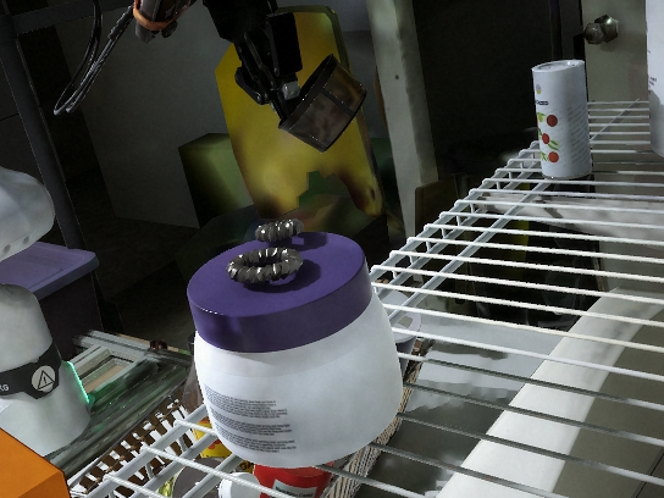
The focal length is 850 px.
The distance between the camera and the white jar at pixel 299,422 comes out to 0.39 metres.
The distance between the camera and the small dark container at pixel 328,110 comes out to 0.80 metres.
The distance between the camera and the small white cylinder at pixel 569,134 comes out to 0.68 metres.
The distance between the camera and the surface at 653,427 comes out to 0.81 metres.
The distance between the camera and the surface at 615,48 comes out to 2.07 metres.
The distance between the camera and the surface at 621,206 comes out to 0.65 metres.
